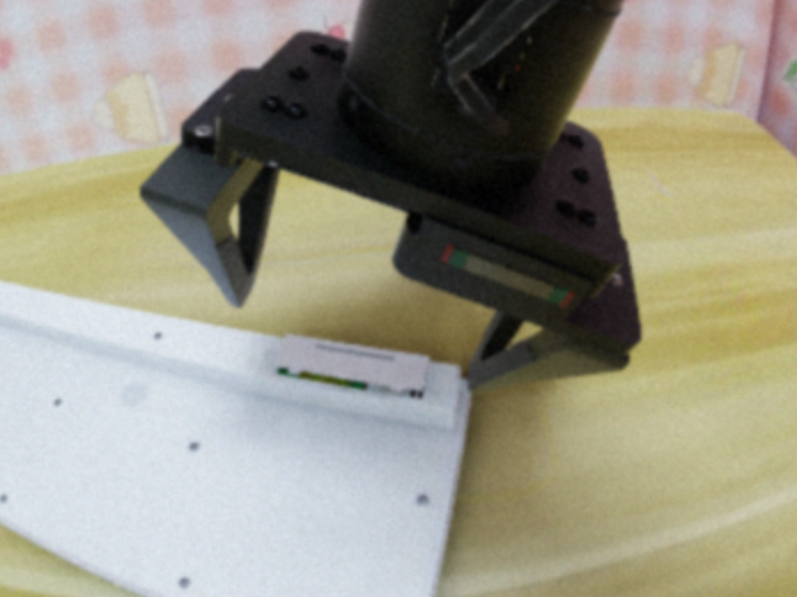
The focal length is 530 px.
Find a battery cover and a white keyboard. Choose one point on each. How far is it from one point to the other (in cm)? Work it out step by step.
Battery cover: at (318, 352), depth ≈ 21.5 cm
White keyboard: at (230, 533), depth ≈ 17.5 cm
Offset in the image plane ≈ 7.0 cm
Depth offset = 21.5 - 17.5 = 4.0 cm
Total distance = √(offset in the image plane² + depth offset²) = √(7.0² + 4.0²) = 8.1 cm
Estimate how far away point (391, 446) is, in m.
0.197
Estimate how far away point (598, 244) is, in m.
0.112
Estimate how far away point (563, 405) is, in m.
0.212
